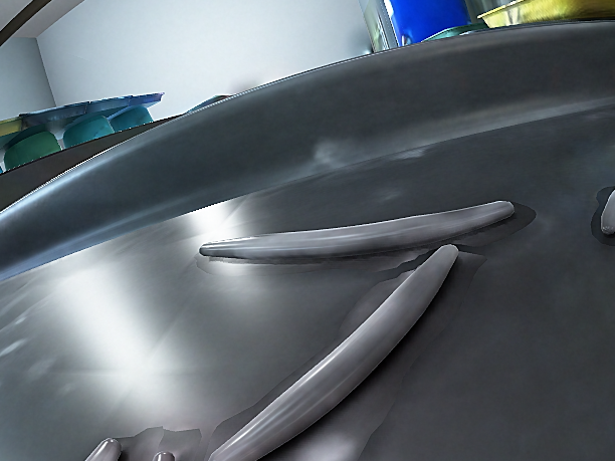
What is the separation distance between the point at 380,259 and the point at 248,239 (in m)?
0.035

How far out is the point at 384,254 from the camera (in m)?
0.069

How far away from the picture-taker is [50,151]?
104.9 centimetres

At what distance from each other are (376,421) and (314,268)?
41 millimetres

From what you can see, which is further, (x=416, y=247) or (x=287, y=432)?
(x=416, y=247)

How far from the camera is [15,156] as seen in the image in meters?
0.958

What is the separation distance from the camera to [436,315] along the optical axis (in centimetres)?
4.8

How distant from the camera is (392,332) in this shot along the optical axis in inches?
1.74

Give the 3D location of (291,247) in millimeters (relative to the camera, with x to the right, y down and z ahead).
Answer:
(-3, 4, 78)

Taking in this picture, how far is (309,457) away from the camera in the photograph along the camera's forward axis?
0.033 meters

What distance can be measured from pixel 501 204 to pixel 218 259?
0.234 ft

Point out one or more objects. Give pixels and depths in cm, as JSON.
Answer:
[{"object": "thin grey strip", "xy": [301, 255], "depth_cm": 7.7}]

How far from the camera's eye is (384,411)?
1.43 inches

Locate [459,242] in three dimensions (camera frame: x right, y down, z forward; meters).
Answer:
(0.029, 0.002, 0.064)

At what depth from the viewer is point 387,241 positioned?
6.8 cm

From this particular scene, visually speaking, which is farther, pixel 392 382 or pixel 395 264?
pixel 395 264

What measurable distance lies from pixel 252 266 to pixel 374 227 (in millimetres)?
31

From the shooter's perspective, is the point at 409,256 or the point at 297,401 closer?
the point at 297,401
